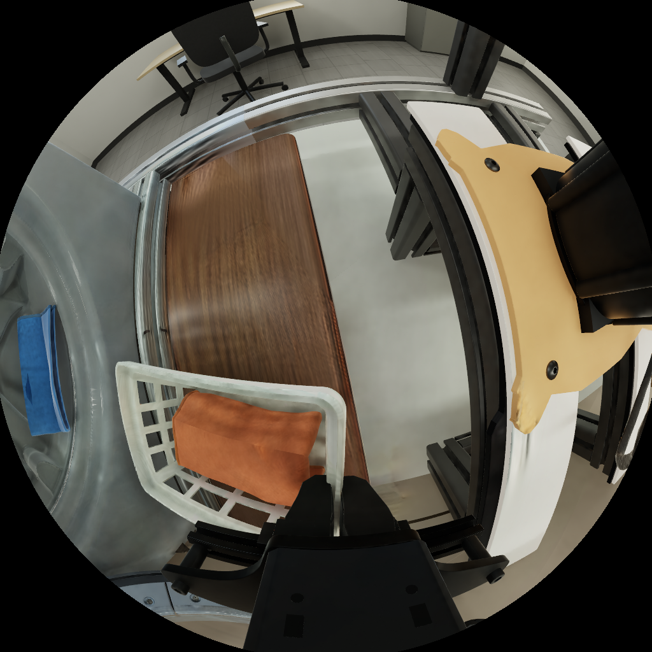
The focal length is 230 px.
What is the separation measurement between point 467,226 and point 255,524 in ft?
1.06

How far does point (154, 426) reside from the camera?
12.1 cm

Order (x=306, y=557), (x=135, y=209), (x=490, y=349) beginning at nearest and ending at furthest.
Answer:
(x=306, y=557) → (x=490, y=349) → (x=135, y=209)

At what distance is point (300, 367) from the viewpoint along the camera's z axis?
0.18 m

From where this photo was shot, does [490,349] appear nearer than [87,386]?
Yes

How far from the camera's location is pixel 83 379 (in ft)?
0.36

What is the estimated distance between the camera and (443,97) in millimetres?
144

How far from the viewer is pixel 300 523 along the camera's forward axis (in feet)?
0.17

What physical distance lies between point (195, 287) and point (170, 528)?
0.784ft

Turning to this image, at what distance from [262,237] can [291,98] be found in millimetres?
166

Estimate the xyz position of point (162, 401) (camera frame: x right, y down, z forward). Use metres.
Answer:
(-0.118, 0.054, 0.130)

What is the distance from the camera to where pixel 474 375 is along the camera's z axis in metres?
0.11

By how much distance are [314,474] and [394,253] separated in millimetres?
229

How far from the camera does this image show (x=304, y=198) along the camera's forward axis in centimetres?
18.7

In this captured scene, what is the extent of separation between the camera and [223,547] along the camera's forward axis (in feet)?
0.14

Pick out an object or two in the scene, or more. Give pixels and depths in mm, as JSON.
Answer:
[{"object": "orange cloth", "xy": [249, 451], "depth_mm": 106}]

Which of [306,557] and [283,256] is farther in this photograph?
[283,256]

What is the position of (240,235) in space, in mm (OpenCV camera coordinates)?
(-80, -84, 194)
